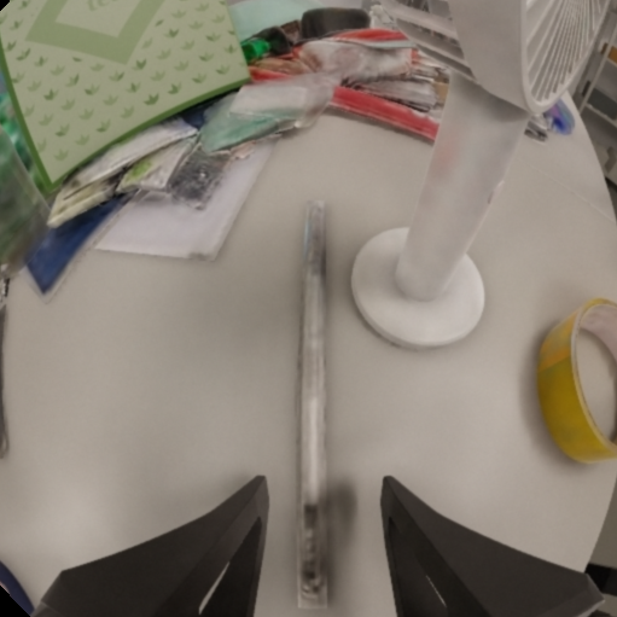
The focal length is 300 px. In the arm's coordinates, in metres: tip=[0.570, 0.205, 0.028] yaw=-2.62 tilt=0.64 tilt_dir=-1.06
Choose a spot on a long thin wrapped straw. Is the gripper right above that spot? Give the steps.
Long thin wrapped straw: at (310, 473)
Spot straight below the gripper: (324, 484)
Error right in the image: about -0.005 m
Error up in the image: about 0.005 m
Image right, in the arm's axes = (cos(yaw), sin(yaw)) = (cos(-2.62), sin(-2.62)) = (-0.867, -0.498)
Image up, in the arm's axes = (-sin(yaw), cos(yaw)) = (0.498, -0.867)
Move = error right * image right + error up * image up = -0.005 * (-0.867, -0.498) + 0.005 * (0.498, -0.867) = (0.007, -0.002) m
New position = tip + move = (0.570, 0.205) + (0.007, -0.002) = (0.577, 0.203) m
Length of the move = sqrt(0.007^2 + (-0.002)^2) = 0.007 m
Lined up (within 0.02 m)? 0.007 < 0.02, so yes
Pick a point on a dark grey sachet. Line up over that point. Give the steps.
Dark grey sachet: at (207, 169)
Spot straight below the gripper: (324, 484)
Error right in the image: about -0.087 m
Error up in the image: about 0.190 m
Image right, in the arm's axes = (cos(yaw), sin(yaw)) = (cos(-2.62), sin(-2.62)) = (-0.867, -0.498)
Image up, in the arm's axes = (-sin(yaw), cos(yaw)) = (0.498, -0.867)
Move = error right * image right + error up * image up = -0.087 * (-0.867, -0.498) + 0.190 * (0.498, -0.867) = (0.170, -0.121) m
New position = tip + move = (0.570, 0.205) + (0.170, -0.121) = (0.740, 0.084) m
Length of the move = sqrt(0.170^2 + (-0.121)^2) = 0.209 m
Already lined up (within 0.02 m)? 0.209 >= 0.02, so no
